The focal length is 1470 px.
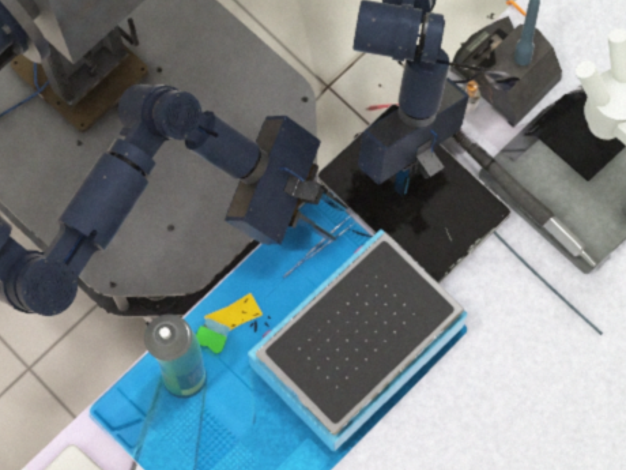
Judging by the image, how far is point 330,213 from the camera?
214.4cm

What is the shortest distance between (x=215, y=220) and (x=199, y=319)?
48.8cm

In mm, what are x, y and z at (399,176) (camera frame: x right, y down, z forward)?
(122, -83, 2079)

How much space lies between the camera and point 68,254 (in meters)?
1.873

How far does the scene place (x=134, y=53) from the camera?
264.2 centimetres

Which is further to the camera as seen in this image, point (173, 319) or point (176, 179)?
point (176, 179)

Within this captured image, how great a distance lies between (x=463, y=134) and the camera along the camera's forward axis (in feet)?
7.033

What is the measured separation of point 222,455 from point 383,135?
0.496 m

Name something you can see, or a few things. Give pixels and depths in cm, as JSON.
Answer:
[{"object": "yellow card", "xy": [238, 315], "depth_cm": 209.6}, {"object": "green cylindrical container", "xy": [185, 365], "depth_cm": 191.1}, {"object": "hot air gun", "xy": [569, 241], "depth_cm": 208.7}, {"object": "blue heating machine", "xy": [395, 307], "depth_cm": 198.2}]

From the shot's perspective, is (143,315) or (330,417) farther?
(143,315)

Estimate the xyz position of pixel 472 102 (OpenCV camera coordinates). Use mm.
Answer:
(236, -195, 2163)

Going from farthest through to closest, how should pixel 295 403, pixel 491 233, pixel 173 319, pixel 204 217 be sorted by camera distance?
pixel 204 217 > pixel 491 233 > pixel 295 403 > pixel 173 319

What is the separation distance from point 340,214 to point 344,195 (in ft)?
0.094

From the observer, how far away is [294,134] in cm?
200.4

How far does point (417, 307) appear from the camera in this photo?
1.982m

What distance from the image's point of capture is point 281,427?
2.049 metres

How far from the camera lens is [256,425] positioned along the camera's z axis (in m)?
2.050

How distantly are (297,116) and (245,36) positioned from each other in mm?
183
